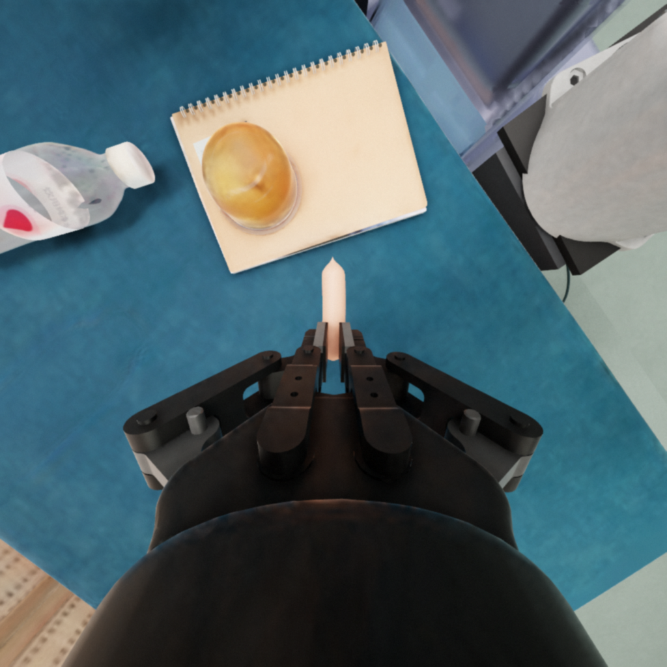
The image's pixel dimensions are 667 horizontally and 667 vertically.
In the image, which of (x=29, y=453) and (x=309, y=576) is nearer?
(x=309, y=576)

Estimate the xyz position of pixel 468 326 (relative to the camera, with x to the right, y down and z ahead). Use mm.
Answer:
(151, -8, 274)

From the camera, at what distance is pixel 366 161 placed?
237mm

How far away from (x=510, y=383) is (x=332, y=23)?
1.332 feet

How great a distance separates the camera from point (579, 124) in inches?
7.87

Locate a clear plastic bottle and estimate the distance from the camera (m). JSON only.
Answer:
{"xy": [81, 199], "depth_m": 0.204}

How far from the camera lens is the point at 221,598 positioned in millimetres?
22

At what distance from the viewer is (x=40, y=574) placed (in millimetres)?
482

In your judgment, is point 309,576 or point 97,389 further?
point 97,389

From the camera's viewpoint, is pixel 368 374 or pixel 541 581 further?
pixel 368 374

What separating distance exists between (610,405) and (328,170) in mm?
419

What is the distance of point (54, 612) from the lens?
1.515 feet

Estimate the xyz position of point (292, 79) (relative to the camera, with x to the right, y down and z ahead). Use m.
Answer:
(-0.037, -0.233, 0.224)

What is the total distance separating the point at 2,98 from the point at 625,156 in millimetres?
533

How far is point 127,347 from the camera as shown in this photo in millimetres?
274

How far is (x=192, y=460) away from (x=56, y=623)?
0.80m

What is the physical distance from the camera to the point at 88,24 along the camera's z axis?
222 mm

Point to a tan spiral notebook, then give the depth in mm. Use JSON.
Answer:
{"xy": [348, 127], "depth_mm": 232}

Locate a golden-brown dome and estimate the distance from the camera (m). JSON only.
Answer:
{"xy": [240, 191], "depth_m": 0.196}

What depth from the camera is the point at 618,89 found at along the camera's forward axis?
17.6cm
